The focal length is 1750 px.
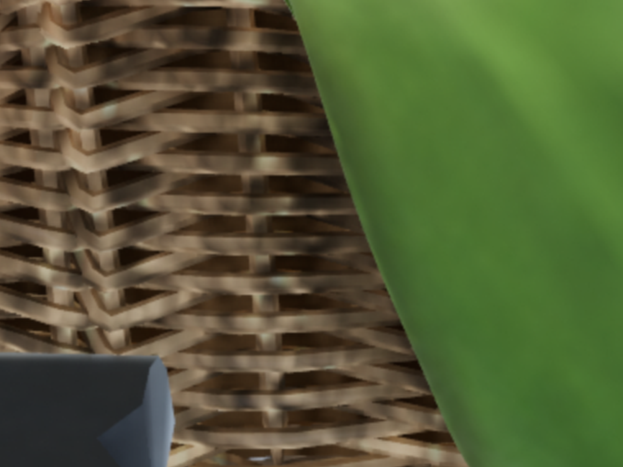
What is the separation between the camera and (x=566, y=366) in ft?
0.535

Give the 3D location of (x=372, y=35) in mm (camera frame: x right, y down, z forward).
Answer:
(5, -17, 148)

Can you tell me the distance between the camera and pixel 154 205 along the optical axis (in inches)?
7.78

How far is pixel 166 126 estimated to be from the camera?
193mm

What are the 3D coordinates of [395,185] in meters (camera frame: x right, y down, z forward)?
(0.008, -0.004, 0.163)

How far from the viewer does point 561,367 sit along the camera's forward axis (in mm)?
164

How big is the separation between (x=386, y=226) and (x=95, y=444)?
0.319 feet

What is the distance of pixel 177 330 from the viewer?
0.204 metres

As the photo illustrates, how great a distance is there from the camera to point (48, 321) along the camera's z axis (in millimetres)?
200

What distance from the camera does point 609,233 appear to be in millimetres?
151

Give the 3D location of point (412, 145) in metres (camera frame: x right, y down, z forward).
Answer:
(0.009, -0.008, 0.156)

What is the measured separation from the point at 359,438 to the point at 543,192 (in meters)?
0.063

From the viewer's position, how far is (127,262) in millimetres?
204

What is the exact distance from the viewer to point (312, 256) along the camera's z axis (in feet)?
0.661
